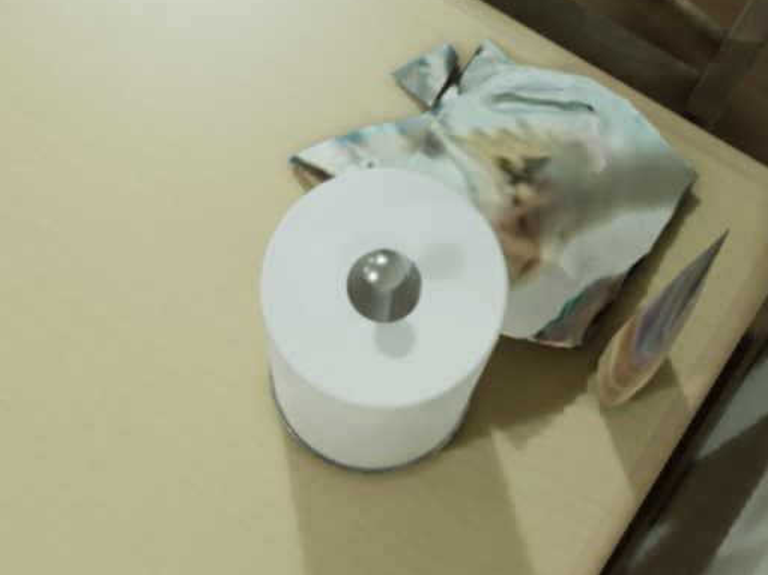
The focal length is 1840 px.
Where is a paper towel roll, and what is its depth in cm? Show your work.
Location: (435, 352)
Edge pixels: (263, 259), (483, 369)
Apparent size = sqrt((483 - 263)^2 + (369 - 259)^2) = 246 px
True size: about 13.8 cm
Distance = focal length * true size / apparent size = 1840 * 13.8 / 246 = 103.2 cm
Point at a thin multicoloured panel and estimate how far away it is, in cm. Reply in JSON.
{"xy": [672, 304], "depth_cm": 107.8}
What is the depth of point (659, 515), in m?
1.951
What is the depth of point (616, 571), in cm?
198.0
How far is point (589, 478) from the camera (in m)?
1.295
